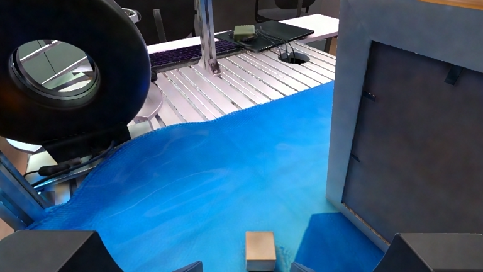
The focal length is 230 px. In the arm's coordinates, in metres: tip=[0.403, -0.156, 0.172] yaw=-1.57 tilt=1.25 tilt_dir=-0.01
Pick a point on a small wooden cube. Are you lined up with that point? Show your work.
Small wooden cube: at (255, 256)
Spot straight below the gripper: below the image
Gap right in the image ≈ 0.011 m
Gap up in the image ≈ 0.041 m
Image right, in the arm's axes = (cos(yaw), sin(yaw)) = (cos(-1.57), sin(-1.57)) = (0.001, -1.000)
Image up, in the arm's axes = (-sin(yaw), cos(yaw)) = (1.000, 0.001)
Move = gap right * image right + gap up * image up = 0.011 * (0.001, -1.000) + 0.041 * (1.000, 0.001) = (0.041, -0.011) m
Goal = tip + move = (0.403, -0.156) + (0.041, -0.011) = (0.444, -0.167) m
Length of the move = sqrt(0.041^2 + (-0.011)^2) = 0.042 m
Lined up (within 0.02 m)? 0.042 >= 0.02, so no
